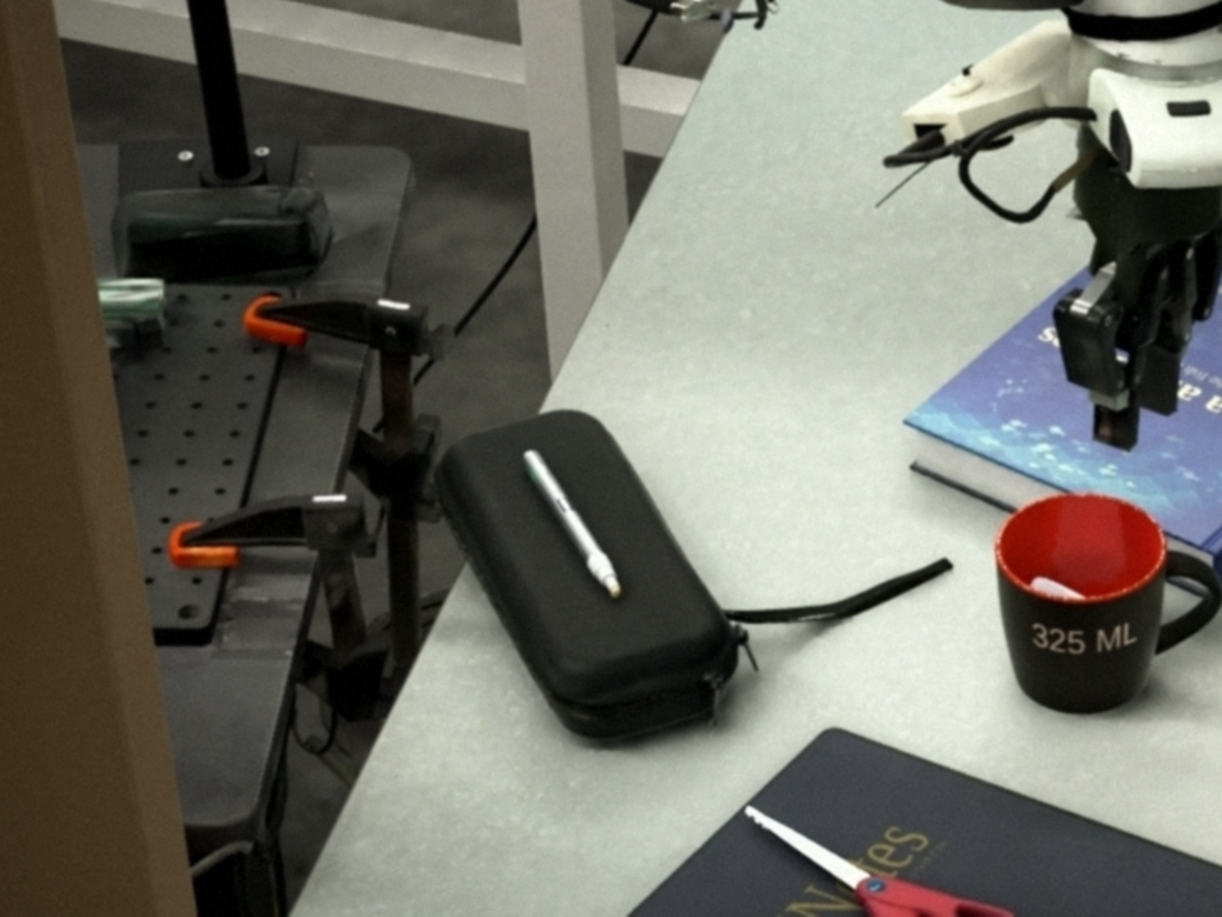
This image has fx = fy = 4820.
Operator: More than 0.04 m wide: is that true of the black cup at (1062, 675)?
Robot: yes
Operator: Can you tell how far the black cup at (1062, 675) is from the camera (m)? Reply in plain English.
Robot: The range from the camera to the black cup at (1062, 675) is 2.49 m.
Operator: What is the direct line distance between the silver marker pen at (606, 577) and the red scissors at (887, 902) (m)? Reply in plain English.
Robot: The red scissors at (887, 902) lies at a distance from the silver marker pen at (606, 577) of about 0.26 m.
Operator: Estimate the camera's range to the silver marker pen. Measure in m. Reply in plain English.
Robot: The distance from the camera to the silver marker pen is 2.51 m.
